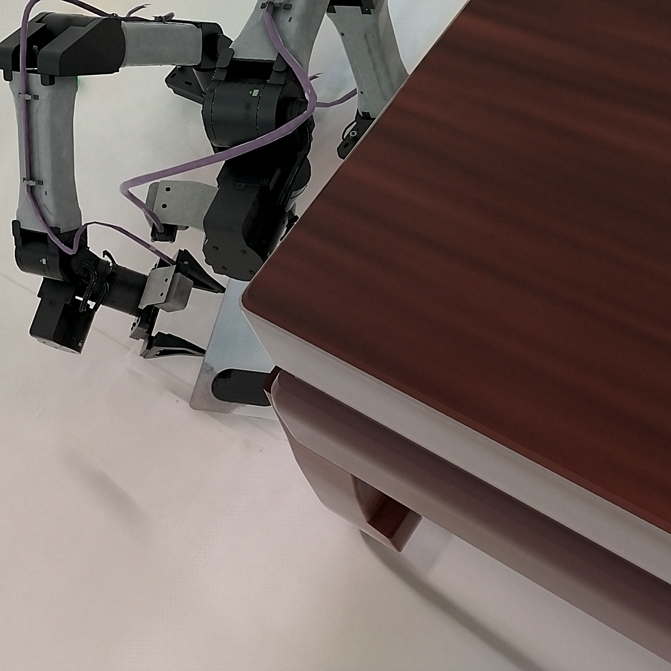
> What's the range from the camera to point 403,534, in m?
By my estimate, point 403,534 is 0.910m from the camera.
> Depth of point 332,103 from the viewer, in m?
The distance between the camera and point 332,103 comes out to 1.121m.
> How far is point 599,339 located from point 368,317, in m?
In the real scene, point 599,339 and point 368,317 are separated by 0.146m, point to point.
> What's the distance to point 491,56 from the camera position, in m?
The camera is separated from point 491,56 by 0.654m.
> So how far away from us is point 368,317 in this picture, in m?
By my estimate, point 368,317 is 0.568m from the camera.
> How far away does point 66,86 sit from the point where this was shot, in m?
In this image, the depth of point 66,86 is roughly 0.972m.
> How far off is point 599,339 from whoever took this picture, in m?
From the lens, point 599,339 is about 0.527m away.
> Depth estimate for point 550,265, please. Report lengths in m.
Along the camera's viewing axis, point 550,265 is 0.558m out.
